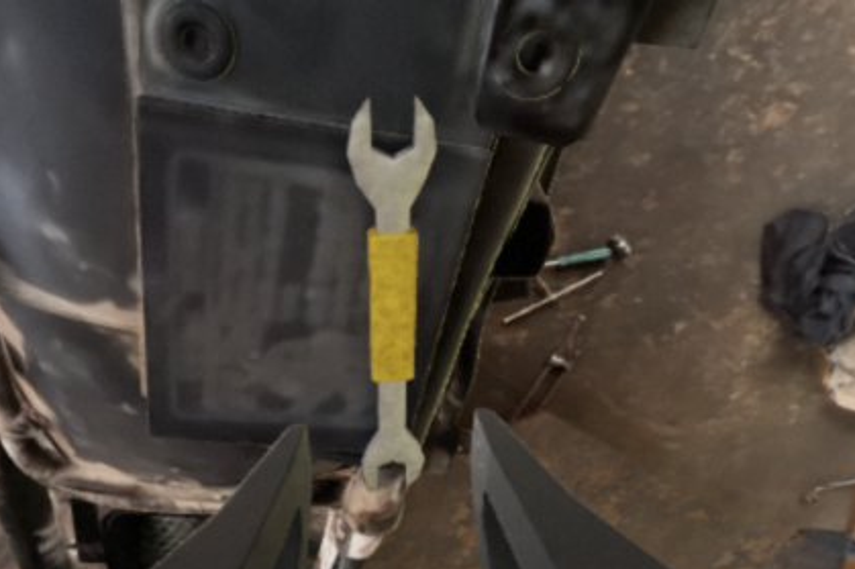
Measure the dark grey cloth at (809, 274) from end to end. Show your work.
True span: about 22.6 cm
Opposite edges: (767, 223), (850, 325)
Span in pixels = sqrt((850 - 767)^2 + (325 - 223)^2) = 132 px
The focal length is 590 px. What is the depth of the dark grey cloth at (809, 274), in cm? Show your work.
Distance = focal length * true span / span in pixels = 590 * 22.6 / 132 = 101.0 cm
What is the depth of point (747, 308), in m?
1.079
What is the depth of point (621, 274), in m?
1.047
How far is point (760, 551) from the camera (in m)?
1.469
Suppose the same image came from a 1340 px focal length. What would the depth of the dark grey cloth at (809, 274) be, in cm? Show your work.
Distance = focal length * true span / span in pixels = 1340 * 22.6 / 132 = 229.4 cm
